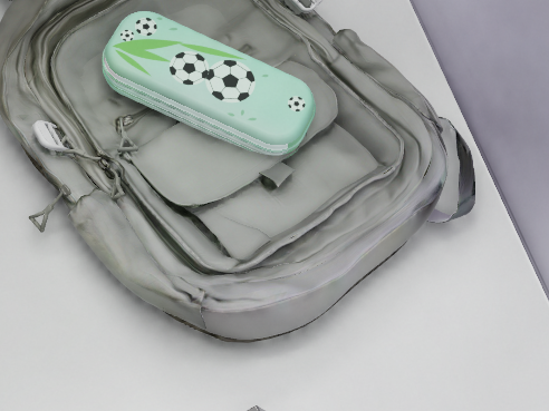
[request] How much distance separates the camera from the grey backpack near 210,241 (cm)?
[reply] Roughly 110.2 centimetres.
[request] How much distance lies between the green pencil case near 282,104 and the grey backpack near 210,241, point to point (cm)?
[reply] Roughly 15.4 centimetres.
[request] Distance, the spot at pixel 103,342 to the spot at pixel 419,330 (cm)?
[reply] Roughly 30.4 centimetres.
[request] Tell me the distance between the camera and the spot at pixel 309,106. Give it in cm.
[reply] Roughly 114.6 centimetres.
